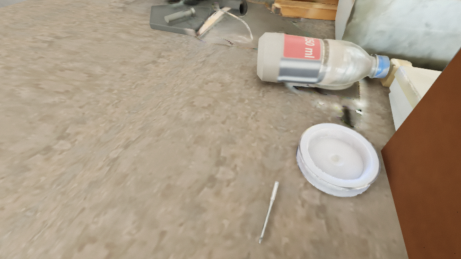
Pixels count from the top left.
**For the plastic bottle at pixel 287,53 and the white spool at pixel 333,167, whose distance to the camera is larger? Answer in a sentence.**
The farther one is the plastic bottle.

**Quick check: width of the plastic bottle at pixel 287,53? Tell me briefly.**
2.3 in

